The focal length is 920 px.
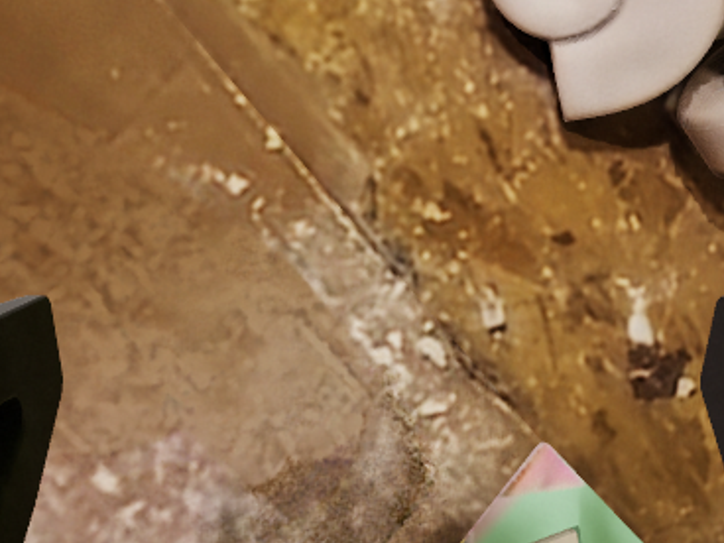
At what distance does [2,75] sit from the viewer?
8.76 inches

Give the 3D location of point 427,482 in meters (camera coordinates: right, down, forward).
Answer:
(0.019, 0.063, 0.275)

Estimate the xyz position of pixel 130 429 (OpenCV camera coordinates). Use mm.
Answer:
(-61, 41, 241)

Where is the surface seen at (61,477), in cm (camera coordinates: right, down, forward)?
(-7.7, 5.3, 23.5)

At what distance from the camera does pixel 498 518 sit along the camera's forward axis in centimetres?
26.1

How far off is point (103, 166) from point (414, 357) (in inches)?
4.09

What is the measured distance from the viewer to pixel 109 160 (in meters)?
0.234

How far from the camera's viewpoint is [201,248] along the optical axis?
0.244 metres

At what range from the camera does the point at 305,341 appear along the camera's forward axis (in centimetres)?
25.7

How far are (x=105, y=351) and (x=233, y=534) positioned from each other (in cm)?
6.2

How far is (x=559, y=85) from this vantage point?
277 mm

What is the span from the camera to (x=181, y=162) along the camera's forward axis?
0.790 ft

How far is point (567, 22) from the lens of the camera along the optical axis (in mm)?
263

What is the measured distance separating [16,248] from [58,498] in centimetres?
6.5

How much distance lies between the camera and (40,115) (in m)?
0.226

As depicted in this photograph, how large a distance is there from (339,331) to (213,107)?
72 mm
